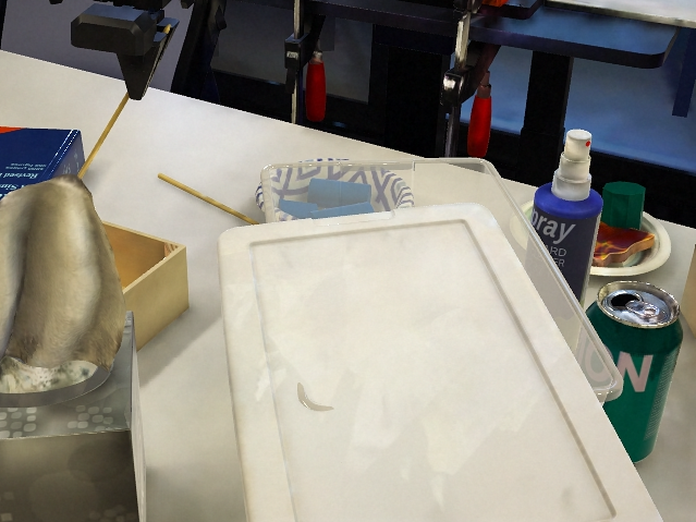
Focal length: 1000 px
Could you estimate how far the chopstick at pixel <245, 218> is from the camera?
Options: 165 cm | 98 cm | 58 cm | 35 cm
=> 98 cm
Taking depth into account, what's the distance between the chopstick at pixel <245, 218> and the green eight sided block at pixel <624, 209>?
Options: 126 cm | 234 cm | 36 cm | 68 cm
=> 36 cm
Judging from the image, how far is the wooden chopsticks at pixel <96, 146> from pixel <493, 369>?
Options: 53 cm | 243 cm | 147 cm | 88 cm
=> 53 cm
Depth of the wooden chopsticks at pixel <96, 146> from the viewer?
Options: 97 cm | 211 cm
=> 97 cm
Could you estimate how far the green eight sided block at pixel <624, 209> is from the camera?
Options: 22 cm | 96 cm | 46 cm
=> 96 cm
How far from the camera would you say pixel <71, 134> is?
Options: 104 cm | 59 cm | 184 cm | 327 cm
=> 104 cm
